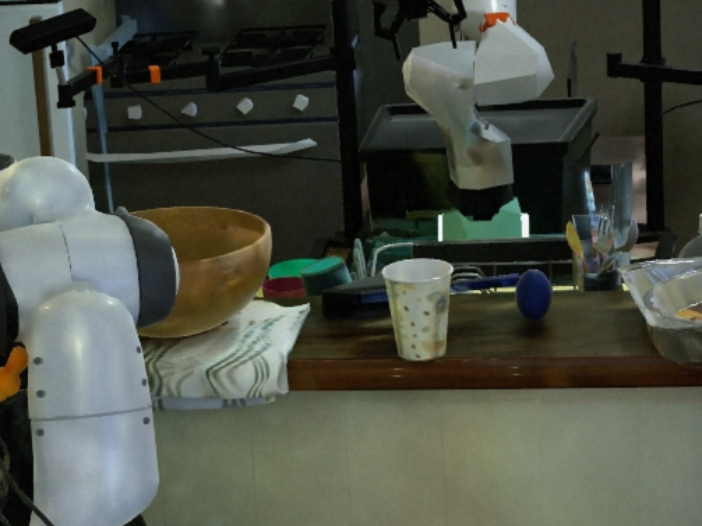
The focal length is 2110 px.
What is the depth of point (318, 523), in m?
2.833
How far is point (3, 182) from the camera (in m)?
2.021
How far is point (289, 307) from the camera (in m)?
2.857
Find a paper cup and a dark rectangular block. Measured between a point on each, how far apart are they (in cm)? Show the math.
Paper cup: pixel (427, 335), depth ≈ 264.2 cm
Dark rectangular block: pixel (360, 303), depth ≈ 281.4 cm
Offset across the image ≈ 8.5 cm
Depth offset = 281.4 − 264.2 = 17.2 cm
Straight-line distance = √(offset across the image² + depth offset²) = √(8.5² + 17.2²) = 19.2 cm
